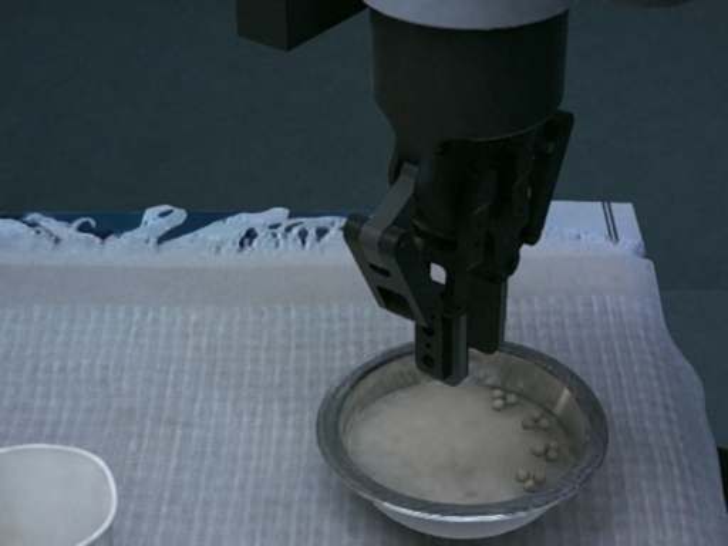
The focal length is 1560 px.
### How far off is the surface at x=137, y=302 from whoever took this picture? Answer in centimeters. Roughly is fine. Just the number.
89

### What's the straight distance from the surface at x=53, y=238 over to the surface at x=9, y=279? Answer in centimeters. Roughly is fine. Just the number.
5

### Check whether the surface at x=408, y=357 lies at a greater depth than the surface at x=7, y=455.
yes

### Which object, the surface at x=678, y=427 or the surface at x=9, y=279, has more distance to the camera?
surface at x=9, y=279

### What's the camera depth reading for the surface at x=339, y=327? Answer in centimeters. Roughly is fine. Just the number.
86

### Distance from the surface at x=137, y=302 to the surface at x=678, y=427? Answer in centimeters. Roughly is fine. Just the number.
31

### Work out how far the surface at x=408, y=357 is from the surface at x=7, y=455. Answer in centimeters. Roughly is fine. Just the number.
22

